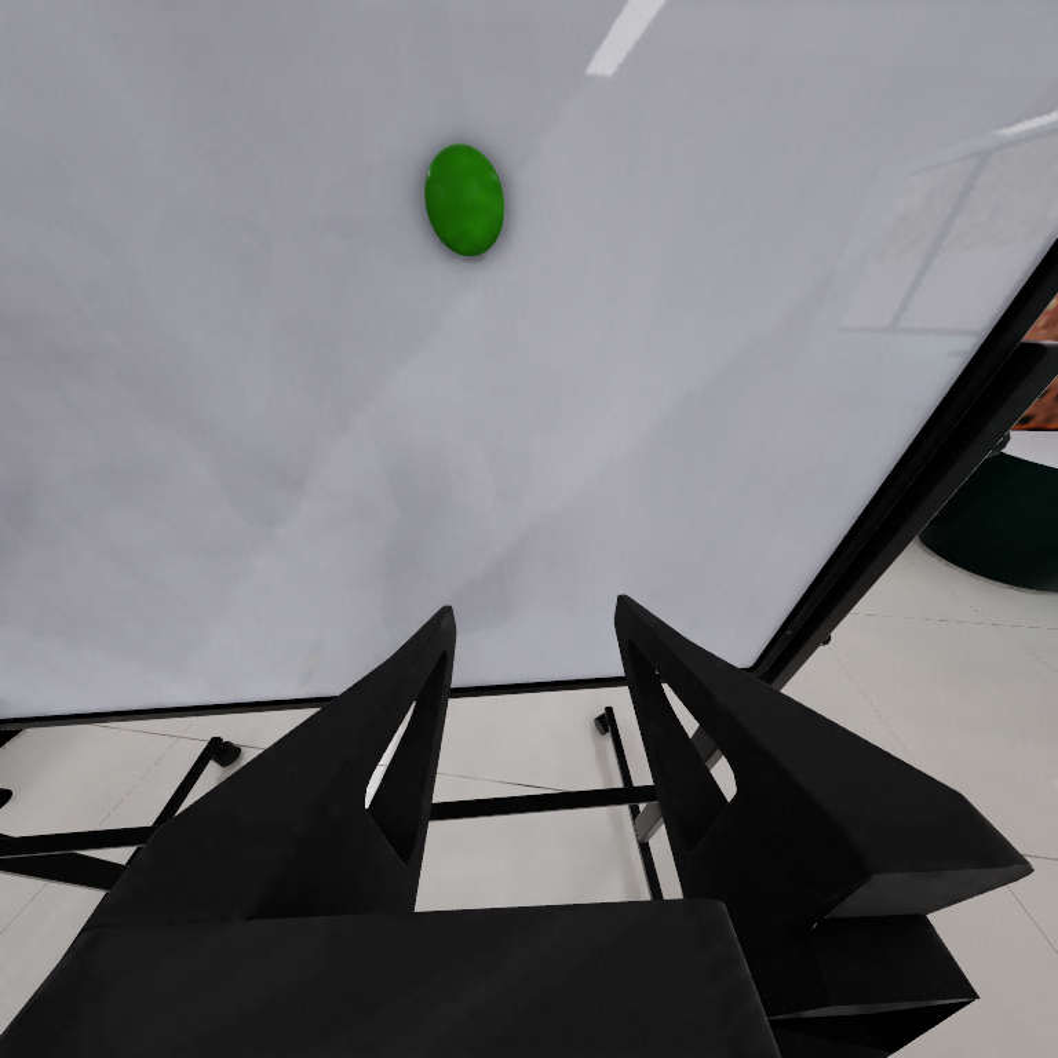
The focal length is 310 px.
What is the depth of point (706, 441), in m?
0.188
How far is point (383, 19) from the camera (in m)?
0.099
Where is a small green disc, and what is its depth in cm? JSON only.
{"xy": [449, 205], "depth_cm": 11.7}
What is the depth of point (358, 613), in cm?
25.5
